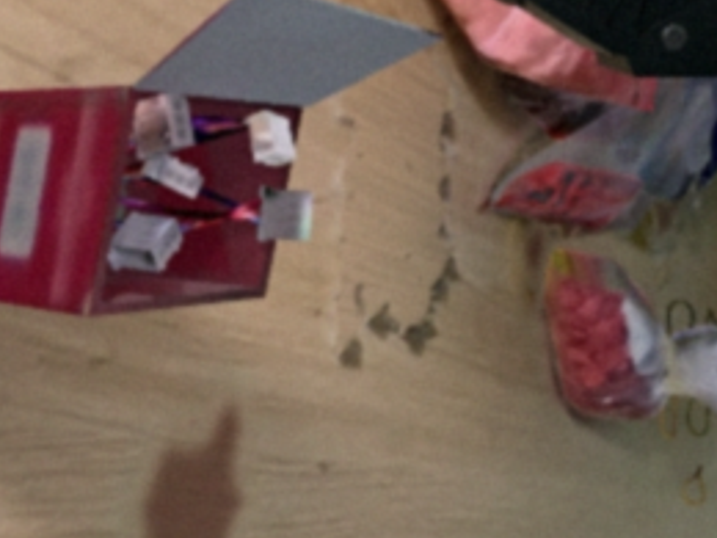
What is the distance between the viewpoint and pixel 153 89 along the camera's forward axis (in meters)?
0.20

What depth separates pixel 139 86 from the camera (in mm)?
202

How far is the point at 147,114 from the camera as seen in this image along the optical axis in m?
0.20

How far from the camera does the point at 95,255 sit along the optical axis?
0.661ft

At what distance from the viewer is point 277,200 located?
9.01 inches

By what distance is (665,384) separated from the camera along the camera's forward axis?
0.57 metres

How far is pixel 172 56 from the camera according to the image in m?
0.19

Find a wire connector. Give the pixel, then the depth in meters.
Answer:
(277, 150), 0.224 meters
